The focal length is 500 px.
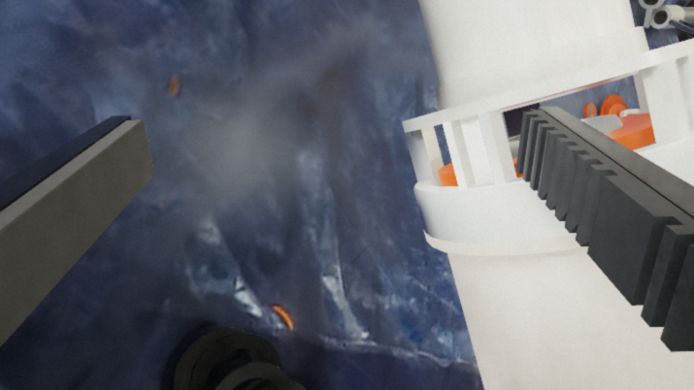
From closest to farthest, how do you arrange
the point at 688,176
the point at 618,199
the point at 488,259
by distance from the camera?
1. the point at 618,199
2. the point at 688,176
3. the point at 488,259

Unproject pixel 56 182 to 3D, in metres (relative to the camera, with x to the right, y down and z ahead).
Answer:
(-0.039, -0.002, 0.068)

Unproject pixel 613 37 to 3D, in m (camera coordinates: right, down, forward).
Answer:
(0.062, -0.036, 0.116)

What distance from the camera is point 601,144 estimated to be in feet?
0.253

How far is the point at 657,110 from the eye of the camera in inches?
4.29

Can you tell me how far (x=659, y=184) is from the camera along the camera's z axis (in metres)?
0.063

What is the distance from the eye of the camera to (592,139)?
0.079 m

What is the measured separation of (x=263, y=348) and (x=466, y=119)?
0.276 metres

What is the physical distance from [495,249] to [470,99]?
3.9cm

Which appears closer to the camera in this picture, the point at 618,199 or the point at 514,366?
the point at 618,199

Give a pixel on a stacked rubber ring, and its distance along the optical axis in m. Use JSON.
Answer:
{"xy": [257, 341], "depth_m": 0.348}

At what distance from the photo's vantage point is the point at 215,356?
1.091 ft

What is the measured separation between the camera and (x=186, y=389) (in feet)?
1.063

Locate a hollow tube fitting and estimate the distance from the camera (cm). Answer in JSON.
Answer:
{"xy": [653, 0], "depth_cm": 67.2}

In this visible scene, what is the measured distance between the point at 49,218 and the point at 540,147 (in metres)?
0.077

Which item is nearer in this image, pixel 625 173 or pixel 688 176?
pixel 625 173

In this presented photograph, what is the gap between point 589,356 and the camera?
0.387ft

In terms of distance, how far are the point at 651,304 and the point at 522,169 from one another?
0.149 ft

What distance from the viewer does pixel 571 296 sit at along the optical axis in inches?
4.58
